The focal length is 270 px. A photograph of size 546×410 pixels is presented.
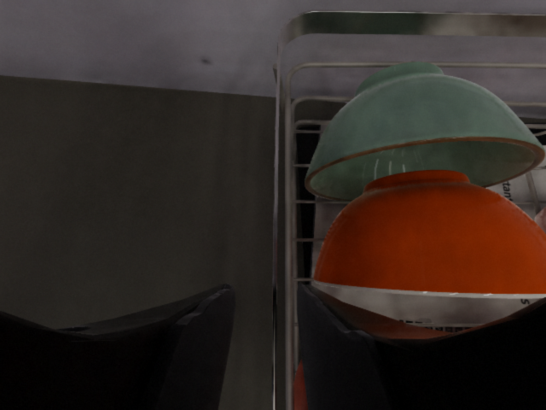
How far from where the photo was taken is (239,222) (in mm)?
238

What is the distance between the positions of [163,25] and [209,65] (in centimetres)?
4.6

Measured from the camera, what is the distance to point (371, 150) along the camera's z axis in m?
0.12

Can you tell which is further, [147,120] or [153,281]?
[147,120]

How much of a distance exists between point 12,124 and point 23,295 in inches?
6.42

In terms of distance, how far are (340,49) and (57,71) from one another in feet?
0.87

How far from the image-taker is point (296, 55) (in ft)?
0.73

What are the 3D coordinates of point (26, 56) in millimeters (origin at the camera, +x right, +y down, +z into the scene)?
(-224, -134, 247)

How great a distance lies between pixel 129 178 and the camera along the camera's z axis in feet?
0.81

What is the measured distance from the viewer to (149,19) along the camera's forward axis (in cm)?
20.1

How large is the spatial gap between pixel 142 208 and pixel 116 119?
0.10 metres

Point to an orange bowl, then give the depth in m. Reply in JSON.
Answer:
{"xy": [366, 238], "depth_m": 0.121}

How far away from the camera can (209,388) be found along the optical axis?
0.07 metres

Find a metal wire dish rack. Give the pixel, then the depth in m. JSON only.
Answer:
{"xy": [391, 23], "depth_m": 0.157}

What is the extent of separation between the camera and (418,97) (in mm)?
121

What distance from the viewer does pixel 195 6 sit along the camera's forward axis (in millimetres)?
189

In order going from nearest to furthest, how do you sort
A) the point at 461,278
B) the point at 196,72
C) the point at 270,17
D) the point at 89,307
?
the point at 461,278, the point at 270,17, the point at 89,307, the point at 196,72

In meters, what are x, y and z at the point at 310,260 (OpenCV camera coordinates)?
(0.032, 0.047, 0.226)

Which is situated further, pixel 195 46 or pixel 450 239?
pixel 195 46
